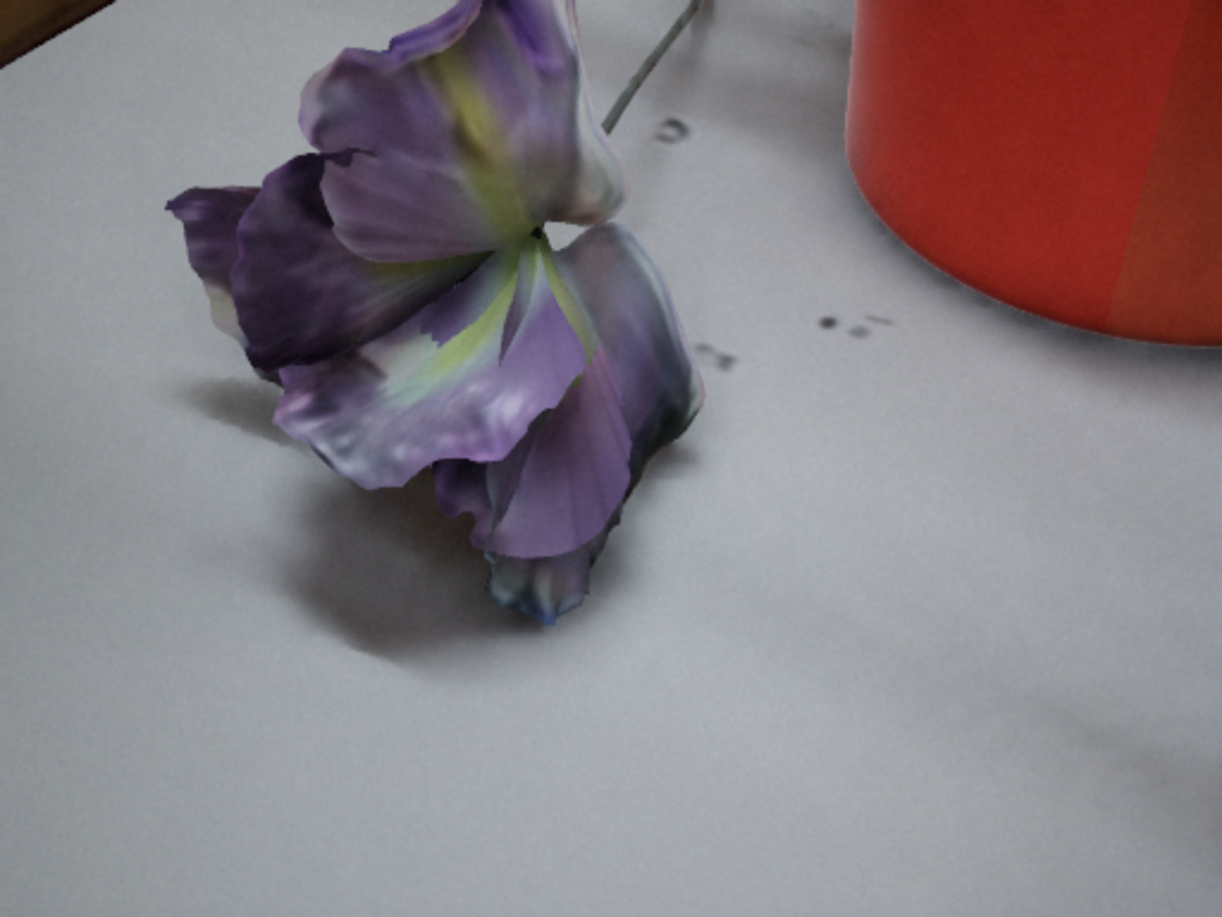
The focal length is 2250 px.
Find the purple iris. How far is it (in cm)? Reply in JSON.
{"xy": [433, 132], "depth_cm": 40.3}
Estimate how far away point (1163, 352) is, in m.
0.52
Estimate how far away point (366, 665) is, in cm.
42.2
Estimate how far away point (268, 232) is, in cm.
39.2
